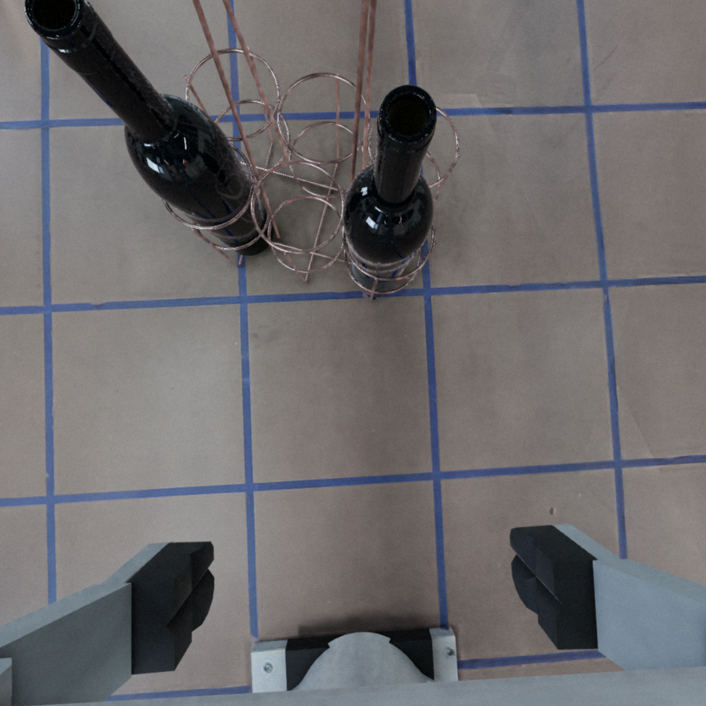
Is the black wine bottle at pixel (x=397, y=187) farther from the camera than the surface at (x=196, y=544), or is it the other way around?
the black wine bottle at pixel (x=397, y=187)
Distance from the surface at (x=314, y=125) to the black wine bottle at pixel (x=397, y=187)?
23.9 centimetres
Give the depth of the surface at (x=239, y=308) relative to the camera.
39.1 centimetres
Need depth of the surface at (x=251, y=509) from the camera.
38.1 centimetres
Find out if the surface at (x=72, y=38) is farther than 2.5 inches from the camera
yes
